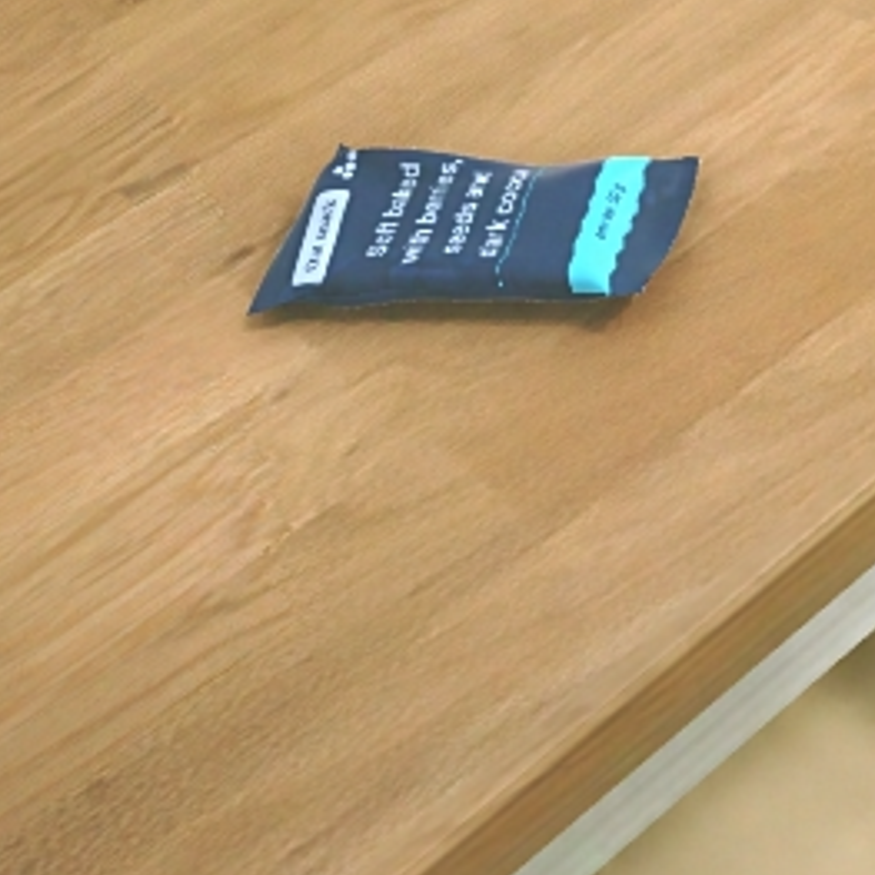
In the real world, the longest dimension of the protein bar is about 0.112 m.
